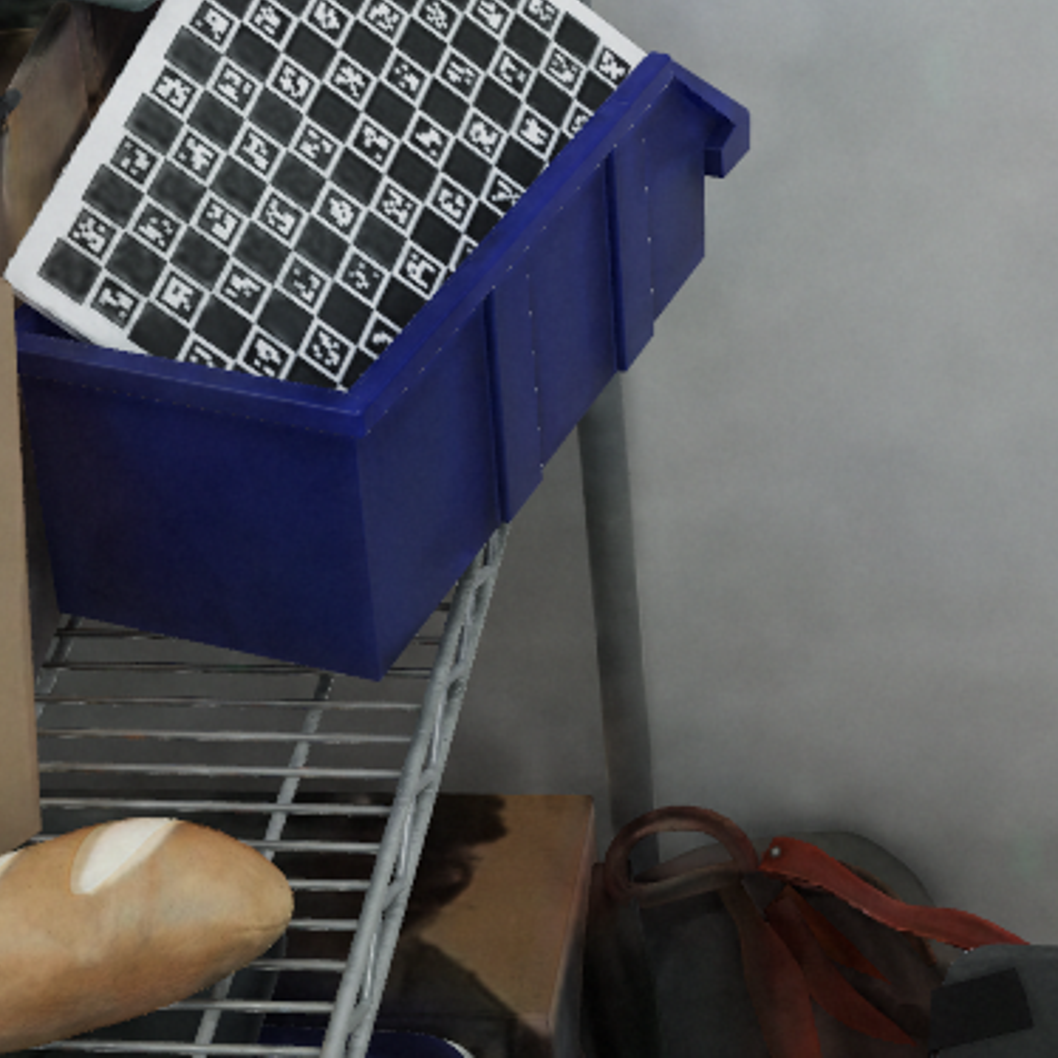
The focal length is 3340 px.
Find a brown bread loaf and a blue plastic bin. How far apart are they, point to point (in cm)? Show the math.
Brown bread loaf: at (9, 968), depth ~ 103.2 cm
Blue plastic bin: at (473, 377), depth ~ 124.2 cm
Gap across the image ~ 20.7 cm
Depth gap = 124.2 - 103.2 = 21.0 cm
Distance = sqrt(gap across the image**2 + depth gap**2) = sqrt(20.7**2 + 21.0**2) = 29.5 cm
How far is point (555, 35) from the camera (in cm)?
142.7
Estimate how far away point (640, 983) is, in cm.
169.6
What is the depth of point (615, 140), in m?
1.32
